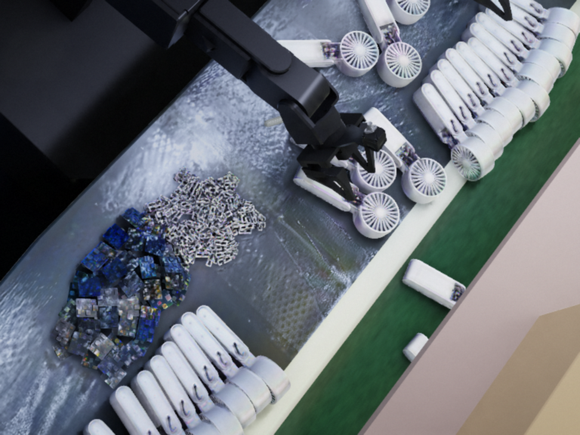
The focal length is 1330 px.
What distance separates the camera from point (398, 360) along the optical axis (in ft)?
6.739

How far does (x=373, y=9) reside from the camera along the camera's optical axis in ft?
7.053

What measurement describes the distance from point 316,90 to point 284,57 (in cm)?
6.5

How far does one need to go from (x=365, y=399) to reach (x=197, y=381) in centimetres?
29.2

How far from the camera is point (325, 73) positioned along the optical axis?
6.946ft

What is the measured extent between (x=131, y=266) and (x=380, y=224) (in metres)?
0.403

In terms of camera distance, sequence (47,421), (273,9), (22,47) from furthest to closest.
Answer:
1. (22,47)
2. (273,9)
3. (47,421)

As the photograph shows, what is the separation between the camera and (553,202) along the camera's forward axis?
1.657 meters

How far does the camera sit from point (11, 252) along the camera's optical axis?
2613mm

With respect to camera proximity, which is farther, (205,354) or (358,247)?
(358,247)

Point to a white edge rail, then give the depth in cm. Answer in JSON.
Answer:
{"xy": [398, 249], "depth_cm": 209.6}

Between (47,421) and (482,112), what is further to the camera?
(482,112)

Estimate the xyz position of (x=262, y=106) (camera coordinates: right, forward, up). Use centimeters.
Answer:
(-4.3, 205.8, 17.2)

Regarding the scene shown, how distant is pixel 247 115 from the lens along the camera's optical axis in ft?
6.703

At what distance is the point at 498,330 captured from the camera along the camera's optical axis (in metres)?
1.581

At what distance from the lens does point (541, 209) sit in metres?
1.647

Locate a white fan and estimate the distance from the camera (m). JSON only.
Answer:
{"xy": [366, 55], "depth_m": 2.113}

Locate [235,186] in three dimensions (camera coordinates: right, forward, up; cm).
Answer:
(-8.2, 199.2, 4.7)

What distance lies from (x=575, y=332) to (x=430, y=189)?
65.6 centimetres
